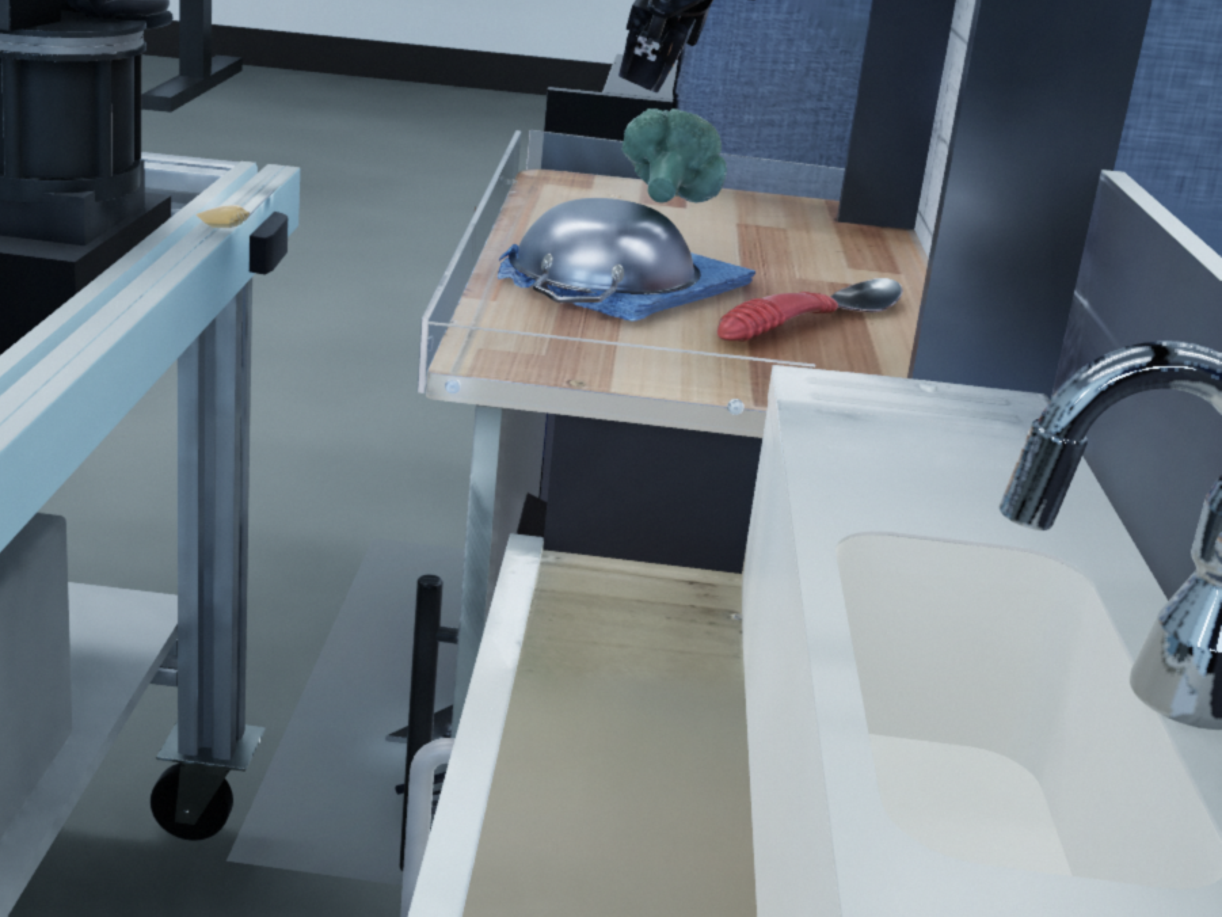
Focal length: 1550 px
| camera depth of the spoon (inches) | 31.5 |
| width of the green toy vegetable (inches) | 1.9 |
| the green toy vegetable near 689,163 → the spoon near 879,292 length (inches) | 4.7 |
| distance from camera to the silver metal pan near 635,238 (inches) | 29.6 |
